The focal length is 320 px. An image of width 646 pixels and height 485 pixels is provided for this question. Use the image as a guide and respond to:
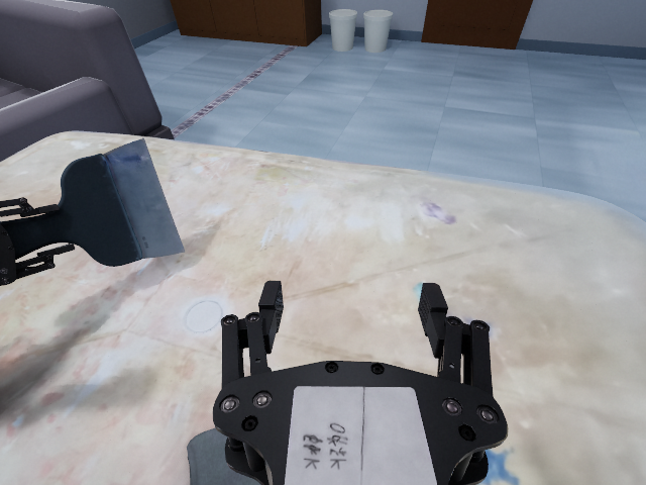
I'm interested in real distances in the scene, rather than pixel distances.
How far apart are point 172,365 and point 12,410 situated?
0.173 meters

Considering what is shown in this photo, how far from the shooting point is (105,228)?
0.424 meters

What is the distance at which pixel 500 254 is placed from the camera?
1.634 ft

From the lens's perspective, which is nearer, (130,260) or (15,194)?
(130,260)

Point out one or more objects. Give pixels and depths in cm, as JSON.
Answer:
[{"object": "white cap", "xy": [204, 317], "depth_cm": 43.8}, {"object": "black scraper", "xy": [94, 191], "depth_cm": 41.4}]

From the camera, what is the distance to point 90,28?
1238mm

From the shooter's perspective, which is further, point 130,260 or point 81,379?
point 130,260

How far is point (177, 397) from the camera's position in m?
0.370

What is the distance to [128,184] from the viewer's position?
437mm

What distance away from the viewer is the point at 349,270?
0.486 meters

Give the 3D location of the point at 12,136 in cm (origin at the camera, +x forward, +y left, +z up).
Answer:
(115.1, 110.3, 37.5)

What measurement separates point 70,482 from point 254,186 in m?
0.479

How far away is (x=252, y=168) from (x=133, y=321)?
14.49 inches

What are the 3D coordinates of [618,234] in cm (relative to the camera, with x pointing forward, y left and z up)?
(51.8, -47.2, 1.2)

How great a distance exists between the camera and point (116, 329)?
43.0 cm

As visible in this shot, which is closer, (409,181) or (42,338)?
(42,338)

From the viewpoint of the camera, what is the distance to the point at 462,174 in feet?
5.979

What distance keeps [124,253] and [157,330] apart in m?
0.115
